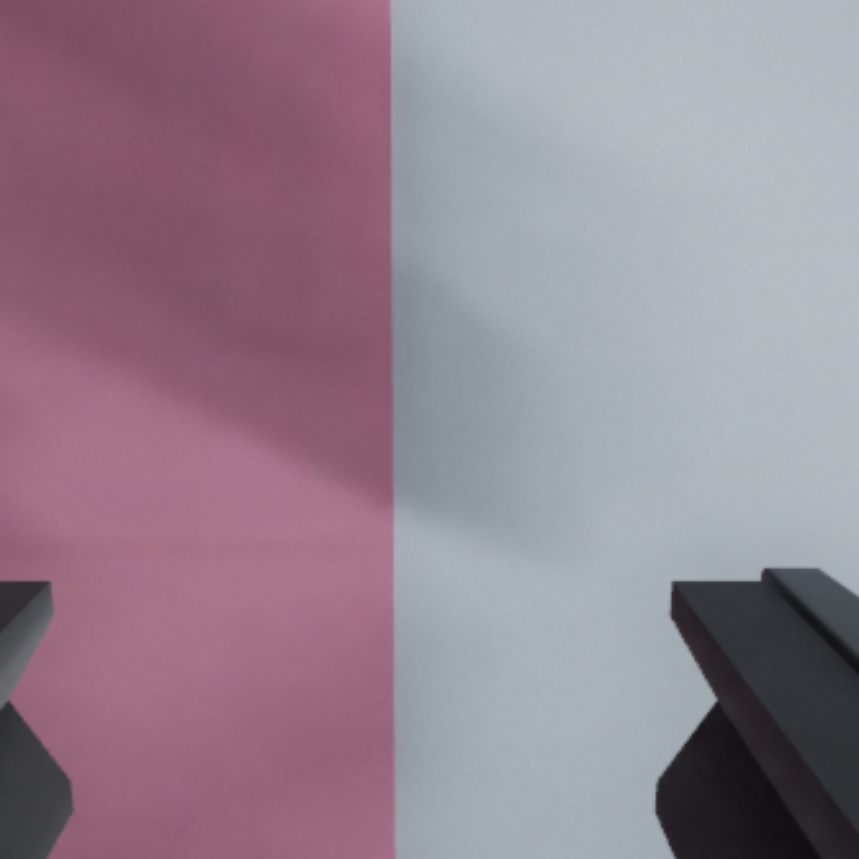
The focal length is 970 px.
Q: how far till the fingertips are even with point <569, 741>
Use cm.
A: 3.9 centimeters
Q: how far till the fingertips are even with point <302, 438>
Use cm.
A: 3.0 centimeters
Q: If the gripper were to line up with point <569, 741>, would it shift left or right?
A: right
